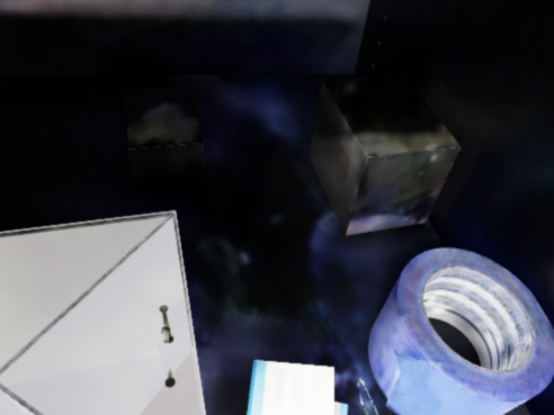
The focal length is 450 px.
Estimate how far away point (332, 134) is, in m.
0.436
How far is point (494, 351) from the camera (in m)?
0.347
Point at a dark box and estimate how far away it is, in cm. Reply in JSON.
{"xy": [355, 140], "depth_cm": 38.7}
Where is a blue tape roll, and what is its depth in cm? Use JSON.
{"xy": [438, 398], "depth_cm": 28.9}
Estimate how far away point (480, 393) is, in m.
0.267
